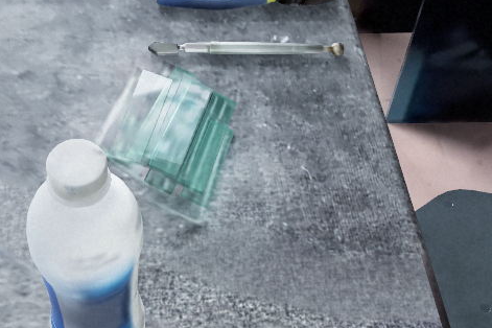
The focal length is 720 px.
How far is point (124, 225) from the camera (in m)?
0.357
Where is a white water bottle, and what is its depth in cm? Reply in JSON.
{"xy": [92, 273], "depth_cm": 35.9}
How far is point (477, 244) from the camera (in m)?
0.993
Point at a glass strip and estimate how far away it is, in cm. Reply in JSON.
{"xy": [192, 102], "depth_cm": 62.1}
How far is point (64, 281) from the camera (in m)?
0.365
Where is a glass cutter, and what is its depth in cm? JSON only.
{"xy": [191, 47], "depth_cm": 66.7}
